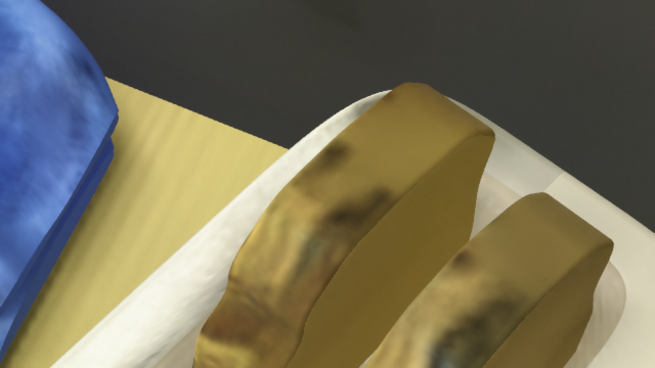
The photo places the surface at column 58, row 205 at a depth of 850mm.
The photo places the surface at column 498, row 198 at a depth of 728mm.
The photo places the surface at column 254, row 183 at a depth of 712mm.
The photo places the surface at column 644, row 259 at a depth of 713mm.
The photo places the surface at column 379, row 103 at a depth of 666mm.
